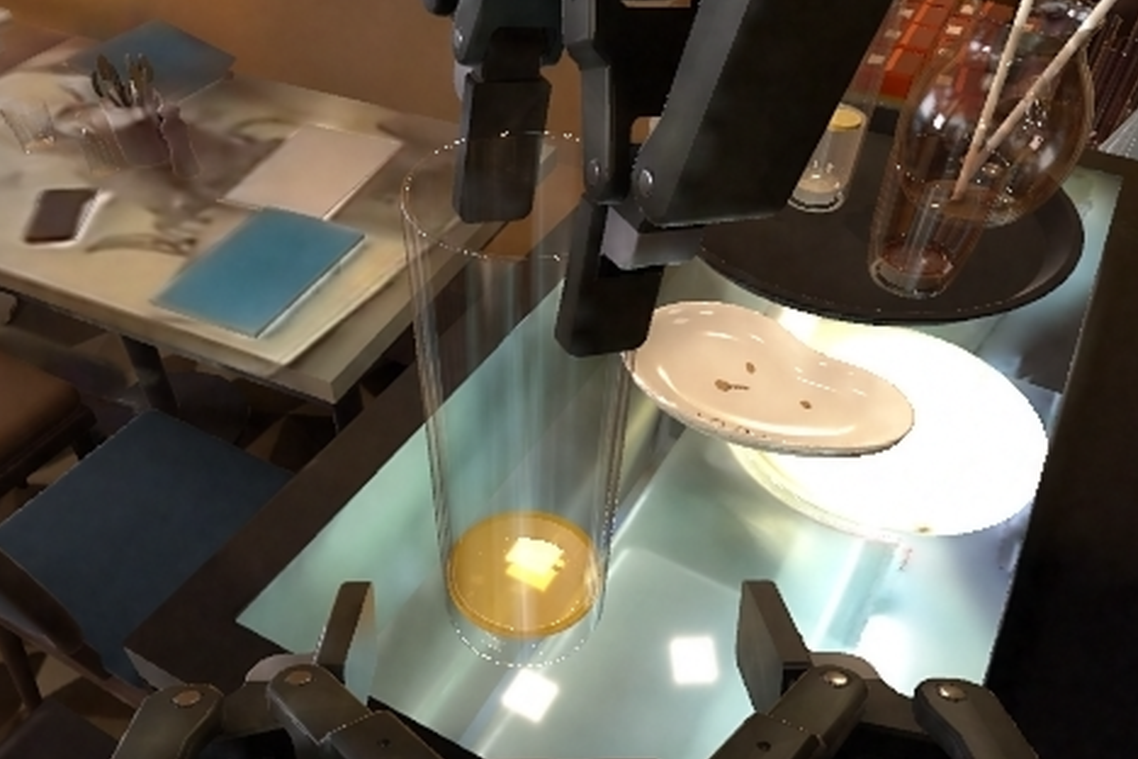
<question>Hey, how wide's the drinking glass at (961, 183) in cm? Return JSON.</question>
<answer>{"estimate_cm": 7.9}</answer>
